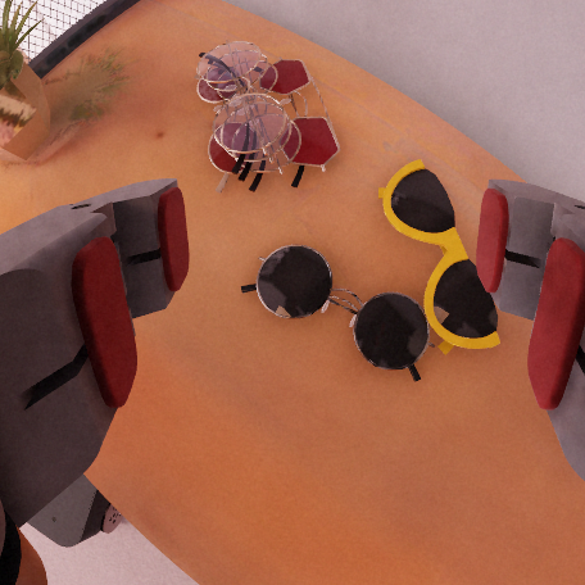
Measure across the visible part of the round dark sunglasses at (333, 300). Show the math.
Physical span ≈ 12.0 cm
Endpoints: (261, 263), (425, 348)
Span in pixels = sqrt((425 - 261)^2 + (348 - 263)^2) = 185 px
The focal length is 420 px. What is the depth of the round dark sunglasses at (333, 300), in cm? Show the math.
Distance from the camera = focal length * physical span / span in pixels = 420 * 12.0 / 185 = 27.2 cm
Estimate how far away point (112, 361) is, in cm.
6.8
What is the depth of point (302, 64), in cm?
30.6
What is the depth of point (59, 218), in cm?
7.4
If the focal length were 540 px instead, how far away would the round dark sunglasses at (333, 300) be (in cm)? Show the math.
Distance from the camera = focal length * physical span / span in pixels = 540 * 12.0 / 185 = 35.0 cm
